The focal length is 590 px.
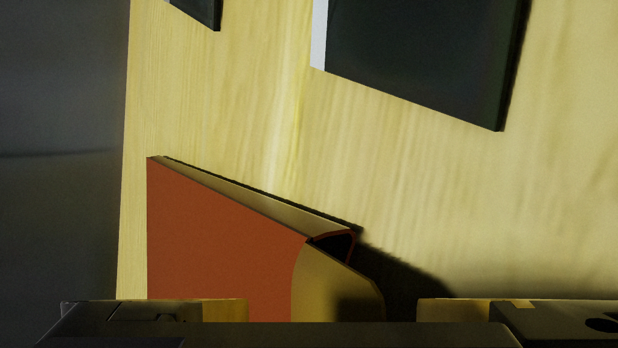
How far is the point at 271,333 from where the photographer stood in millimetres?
85

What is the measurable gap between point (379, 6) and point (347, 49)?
0.022 m

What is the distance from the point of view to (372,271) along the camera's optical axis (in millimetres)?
205

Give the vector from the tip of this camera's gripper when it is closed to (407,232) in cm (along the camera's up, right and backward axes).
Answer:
(2.4, 2.5, -1.8)

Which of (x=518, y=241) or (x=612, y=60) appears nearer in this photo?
(x=612, y=60)

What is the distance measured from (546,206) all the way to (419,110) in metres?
0.051

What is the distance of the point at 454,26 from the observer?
0.161m

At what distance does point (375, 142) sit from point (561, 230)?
0.241ft

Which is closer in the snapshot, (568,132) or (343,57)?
(568,132)

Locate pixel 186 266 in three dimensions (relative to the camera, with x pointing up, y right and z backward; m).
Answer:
(-0.049, -0.065, -0.316)

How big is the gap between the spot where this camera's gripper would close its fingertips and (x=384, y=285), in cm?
3.5

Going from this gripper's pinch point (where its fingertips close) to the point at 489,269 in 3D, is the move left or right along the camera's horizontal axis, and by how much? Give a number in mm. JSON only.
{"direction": "right", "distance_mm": 42}

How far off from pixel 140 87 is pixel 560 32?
0.333 metres

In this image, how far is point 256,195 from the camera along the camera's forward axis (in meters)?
0.258

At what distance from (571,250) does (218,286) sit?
172mm

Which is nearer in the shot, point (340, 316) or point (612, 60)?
point (612, 60)

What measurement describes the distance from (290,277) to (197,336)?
0.125 m

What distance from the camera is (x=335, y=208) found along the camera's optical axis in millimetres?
222

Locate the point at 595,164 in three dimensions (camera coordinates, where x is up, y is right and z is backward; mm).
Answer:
(2, 65, -134)

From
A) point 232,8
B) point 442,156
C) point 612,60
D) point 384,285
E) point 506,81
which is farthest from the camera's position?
point 232,8

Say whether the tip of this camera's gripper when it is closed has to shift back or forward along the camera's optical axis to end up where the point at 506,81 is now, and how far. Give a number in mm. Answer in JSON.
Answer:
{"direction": "back", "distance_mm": 21}

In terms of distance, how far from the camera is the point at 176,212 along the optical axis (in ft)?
1.074

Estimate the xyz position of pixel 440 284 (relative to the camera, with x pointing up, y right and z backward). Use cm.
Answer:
(-3.3, 3.9, -17.8)

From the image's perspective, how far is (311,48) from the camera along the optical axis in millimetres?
226

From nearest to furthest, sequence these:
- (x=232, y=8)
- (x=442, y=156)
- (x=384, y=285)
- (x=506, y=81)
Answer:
(x=506, y=81) → (x=442, y=156) → (x=384, y=285) → (x=232, y=8)

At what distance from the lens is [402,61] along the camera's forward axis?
181 millimetres

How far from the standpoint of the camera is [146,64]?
0.404m
